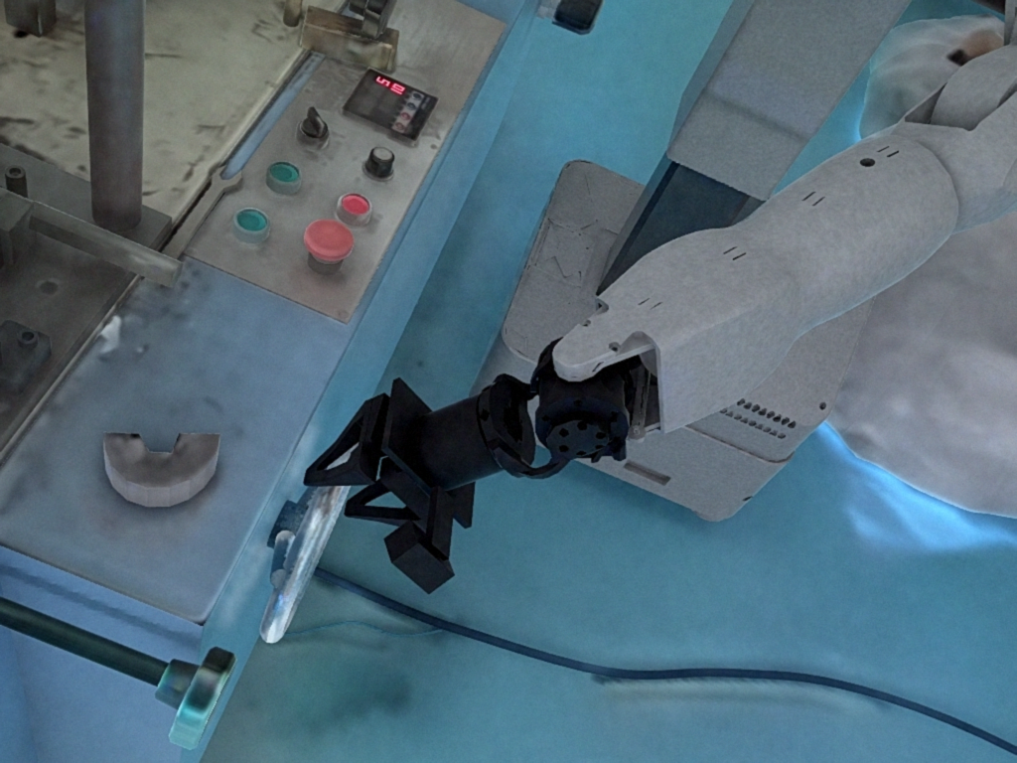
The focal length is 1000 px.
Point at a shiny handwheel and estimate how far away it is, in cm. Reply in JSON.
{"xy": [292, 538], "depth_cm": 80.3}
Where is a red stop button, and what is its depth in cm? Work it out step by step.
Position in the image: (331, 238)
Edge pixels: (303, 240), (353, 240)
Apparent size = 353 − 303 = 50 px
Real size ≈ 4.0 cm
Depth = focal length × real size ÷ apparent size = 1000 × 4.0 ÷ 50 = 80.0 cm
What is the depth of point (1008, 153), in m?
0.734
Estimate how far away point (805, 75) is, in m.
1.220
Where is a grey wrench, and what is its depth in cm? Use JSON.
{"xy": [206, 210], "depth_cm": 82.3}
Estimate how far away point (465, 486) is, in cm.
74.2
